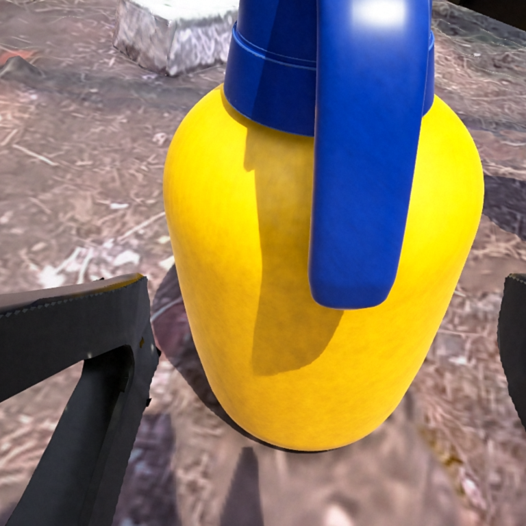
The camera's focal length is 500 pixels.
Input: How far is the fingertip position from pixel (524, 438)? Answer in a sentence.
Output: It measures 264mm.
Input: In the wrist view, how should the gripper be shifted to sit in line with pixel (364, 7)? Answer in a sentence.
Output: The offset is 10mm right and 49mm up.
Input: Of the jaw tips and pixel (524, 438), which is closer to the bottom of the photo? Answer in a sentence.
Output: Pixel (524, 438) is closer to the bottom edge than the jaw tips.
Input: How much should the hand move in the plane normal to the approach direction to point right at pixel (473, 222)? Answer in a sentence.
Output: It's 65mm right and 19mm down in the gripper's frame.
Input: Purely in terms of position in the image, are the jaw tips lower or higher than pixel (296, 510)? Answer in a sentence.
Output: In the image, the jaw tips appear higher than pixel (296, 510).
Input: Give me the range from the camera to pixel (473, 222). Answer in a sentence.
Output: That's 188mm.
